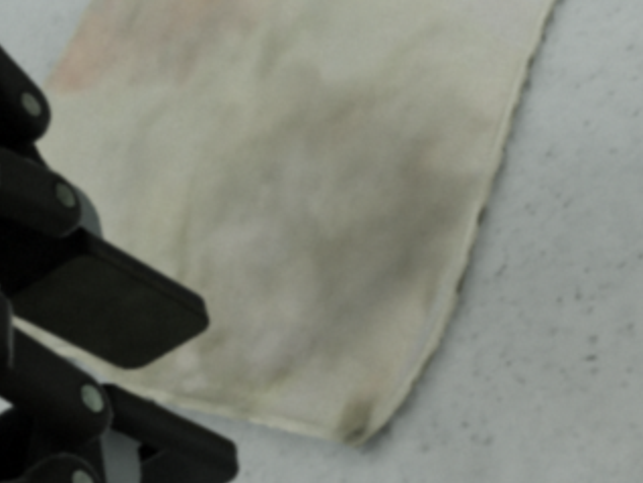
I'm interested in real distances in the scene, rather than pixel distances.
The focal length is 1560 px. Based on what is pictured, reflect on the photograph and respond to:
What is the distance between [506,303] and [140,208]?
193 millimetres

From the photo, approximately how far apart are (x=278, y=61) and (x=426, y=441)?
0.662 feet

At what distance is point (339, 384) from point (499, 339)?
55 millimetres

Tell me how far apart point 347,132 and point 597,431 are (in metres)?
0.173

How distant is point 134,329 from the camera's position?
0.301 meters

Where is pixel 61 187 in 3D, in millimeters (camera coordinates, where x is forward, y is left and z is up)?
(275, 46, 9)

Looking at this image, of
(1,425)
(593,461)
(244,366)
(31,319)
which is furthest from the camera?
(244,366)

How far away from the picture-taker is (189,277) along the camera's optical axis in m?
0.552

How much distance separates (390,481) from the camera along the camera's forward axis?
440mm

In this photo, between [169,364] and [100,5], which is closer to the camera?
[169,364]

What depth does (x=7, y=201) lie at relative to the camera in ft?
0.856

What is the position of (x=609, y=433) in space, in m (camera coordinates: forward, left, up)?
(0.401, -0.074, -0.049)

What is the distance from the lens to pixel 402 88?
0.534 meters

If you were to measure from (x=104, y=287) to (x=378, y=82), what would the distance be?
0.272 m

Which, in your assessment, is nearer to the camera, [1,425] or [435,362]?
[1,425]

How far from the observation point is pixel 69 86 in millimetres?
688

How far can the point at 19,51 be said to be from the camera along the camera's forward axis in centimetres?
74.5

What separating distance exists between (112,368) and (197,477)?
10.65 inches

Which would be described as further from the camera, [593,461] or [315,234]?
[315,234]

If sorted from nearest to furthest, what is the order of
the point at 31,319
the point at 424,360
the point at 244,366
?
the point at 31,319, the point at 424,360, the point at 244,366

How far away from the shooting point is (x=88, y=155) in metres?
0.645

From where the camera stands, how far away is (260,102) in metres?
0.584

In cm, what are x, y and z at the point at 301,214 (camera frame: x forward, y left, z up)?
(53.1, 0.7, 0.9)
